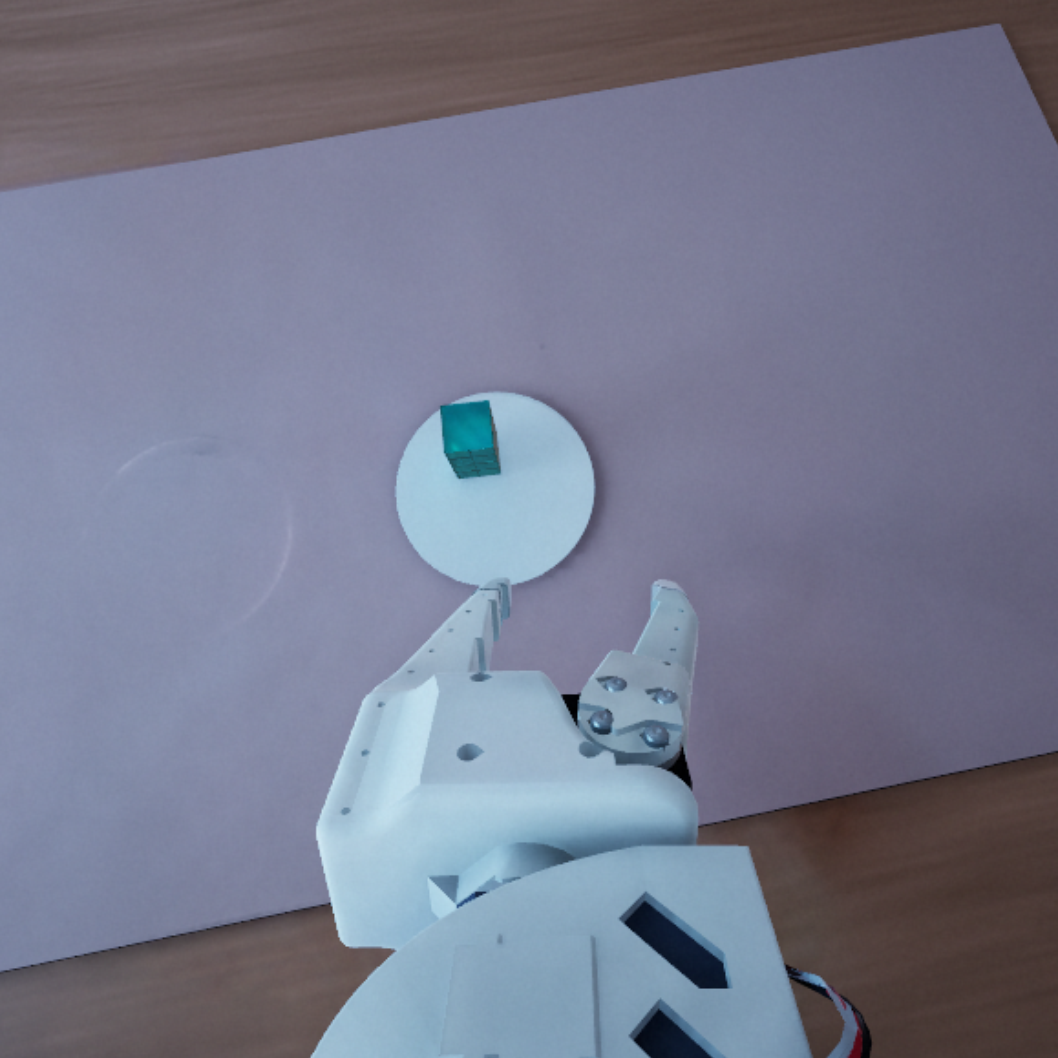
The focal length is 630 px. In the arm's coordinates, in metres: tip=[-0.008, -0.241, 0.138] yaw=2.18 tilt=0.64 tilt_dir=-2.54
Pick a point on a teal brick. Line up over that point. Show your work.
Teal brick: at (463, 443)
Where the gripper would land: (550, 600)
Offset right in the picture: about -0.035 m
Offset up in the picture: about 0.057 m
Picture right, in the arm's axes = (cos(yaw), sin(yaw)) = (cos(2.18), sin(2.18)) = (-0.572, 0.820)
Picture up, in the arm's axes = (-sin(yaw), cos(yaw)) = (-0.820, -0.572)
Move = offset right * picture right + offset up * picture up = -0.035 * (-0.572, 0.820) + 0.057 * (-0.820, -0.572) = (-0.027, -0.061) m
Goal = tip + move = (-0.008, -0.241) + (-0.027, -0.061) = (-0.035, -0.302) m
Distance to move = sqrt((-0.027)^2 + (-0.061)^2) = 0.067 m
Lined up already (within 0.02 m)? 0.067 >= 0.02, so no
